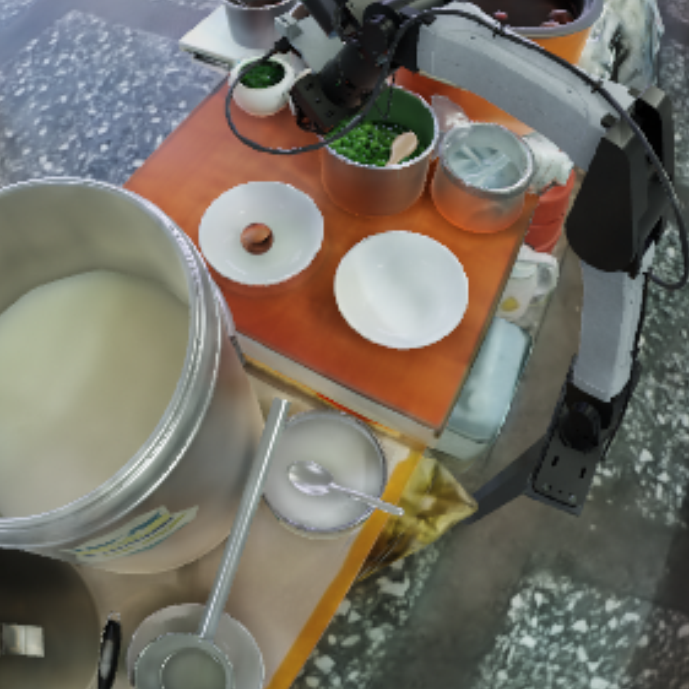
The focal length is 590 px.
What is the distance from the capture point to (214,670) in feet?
2.271

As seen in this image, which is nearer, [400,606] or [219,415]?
[219,415]

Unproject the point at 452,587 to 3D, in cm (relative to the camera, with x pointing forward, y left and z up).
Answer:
(132.5, -25.4, -59.1)

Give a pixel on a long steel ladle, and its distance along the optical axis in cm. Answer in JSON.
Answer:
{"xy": [175, 680], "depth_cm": 67.9}

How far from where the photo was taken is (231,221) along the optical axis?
825 mm

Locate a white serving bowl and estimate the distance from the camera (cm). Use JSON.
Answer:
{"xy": [278, 209], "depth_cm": 83.5}

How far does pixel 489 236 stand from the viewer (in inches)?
33.33

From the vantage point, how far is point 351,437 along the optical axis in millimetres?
779

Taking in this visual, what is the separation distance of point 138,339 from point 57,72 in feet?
6.601

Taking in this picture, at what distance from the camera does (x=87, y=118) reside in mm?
1943

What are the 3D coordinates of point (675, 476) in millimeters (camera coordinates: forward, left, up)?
(1424, -890, -407)

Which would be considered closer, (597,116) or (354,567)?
(597,116)

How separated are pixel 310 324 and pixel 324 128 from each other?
274 millimetres

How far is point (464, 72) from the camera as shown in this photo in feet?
1.421

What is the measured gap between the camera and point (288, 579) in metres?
0.764

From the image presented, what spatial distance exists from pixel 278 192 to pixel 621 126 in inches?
21.82

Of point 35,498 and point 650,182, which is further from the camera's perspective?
point 35,498

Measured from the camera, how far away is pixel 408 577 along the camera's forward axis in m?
1.336

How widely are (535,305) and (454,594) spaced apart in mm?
797
